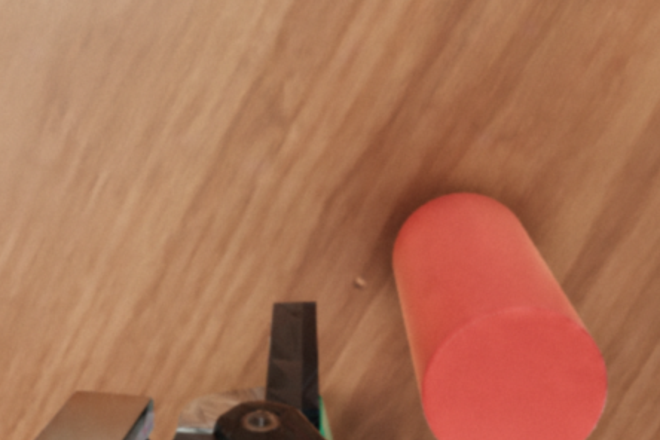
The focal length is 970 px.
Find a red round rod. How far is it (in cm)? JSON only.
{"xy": [482, 351], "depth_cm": 15.4}
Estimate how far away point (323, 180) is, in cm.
21.0
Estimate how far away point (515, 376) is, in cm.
15.5
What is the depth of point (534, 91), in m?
0.204
